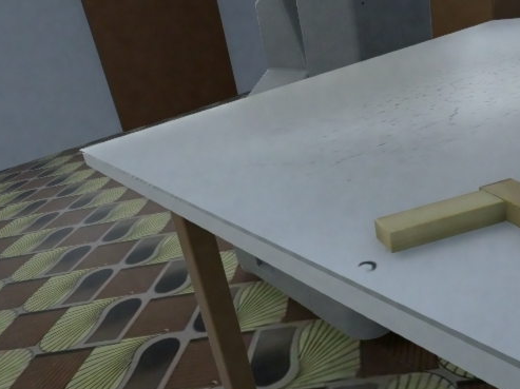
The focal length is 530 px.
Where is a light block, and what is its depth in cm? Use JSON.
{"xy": [417, 219], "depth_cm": 22.0}
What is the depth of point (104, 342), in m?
1.17
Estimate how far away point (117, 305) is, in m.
1.31
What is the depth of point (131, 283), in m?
1.41
